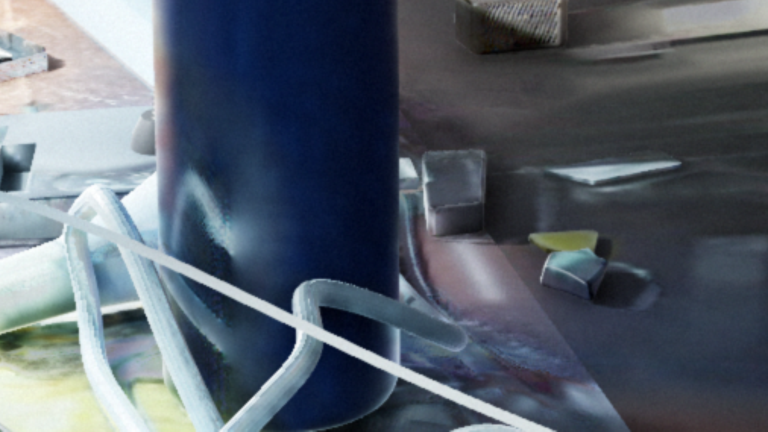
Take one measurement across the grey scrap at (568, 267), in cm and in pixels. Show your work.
True size ≈ 2.4 cm
Opposite edges: (546, 260), (602, 279)
Size in pixels = √((602 − 546)² + (279 − 260)²) = 59 px
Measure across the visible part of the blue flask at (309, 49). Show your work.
True size ≈ 8.3 cm
Opposite edges: (153, 49), (398, 49)
Size in pixels = 398 − 153 = 245 px
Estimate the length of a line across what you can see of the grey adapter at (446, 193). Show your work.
True size ≈ 2.5 cm
Opposite edges: (423, 193), (483, 193)
Size in pixels = 483 − 423 = 60 px
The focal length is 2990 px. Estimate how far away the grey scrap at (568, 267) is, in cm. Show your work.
Depth = focal length × true size ÷ size in pixels = 2990 × 2.4 ÷ 59 = 121.6 cm
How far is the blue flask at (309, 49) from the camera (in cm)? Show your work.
Depth = focal length × true size ÷ size in pixels = 2990 × 8.3 ÷ 245 = 101.3 cm
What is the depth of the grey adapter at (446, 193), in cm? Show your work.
Depth = focal length × true size ÷ size in pixels = 2990 × 2.5 ÷ 60 = 124.6 cm
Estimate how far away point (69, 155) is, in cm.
125.0
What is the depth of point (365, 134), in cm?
101.3
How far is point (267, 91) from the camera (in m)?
0.993
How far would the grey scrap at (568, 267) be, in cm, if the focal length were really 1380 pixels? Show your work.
Depth = focal length × true size ÷ size in pixels = 1380 × 2.4 ÷ 59 = 56.1 cm
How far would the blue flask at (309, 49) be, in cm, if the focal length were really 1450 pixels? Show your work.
Depth = focal length × true size ÷ size in pixels = 1450 × 8.3 ÷ 245 = 49.1 cm
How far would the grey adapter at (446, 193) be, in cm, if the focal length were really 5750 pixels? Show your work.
Depth = focal length × true size ÷ size in pixels = 5750 × 2.5 ÷ 60 = 239.6 cm
